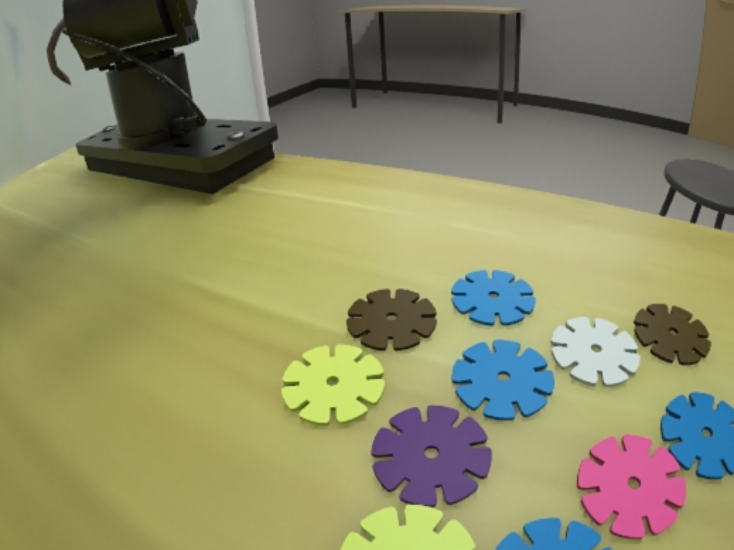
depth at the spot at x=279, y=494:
11cm
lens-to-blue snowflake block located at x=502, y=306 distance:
16cm
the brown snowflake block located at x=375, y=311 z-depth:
17cm
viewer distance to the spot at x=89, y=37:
22cm
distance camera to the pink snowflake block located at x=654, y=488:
9cm
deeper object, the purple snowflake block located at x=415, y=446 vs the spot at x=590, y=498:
the purple snowflake block located at x=415, y=446
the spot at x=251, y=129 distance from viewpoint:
29cm
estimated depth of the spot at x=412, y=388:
14cm
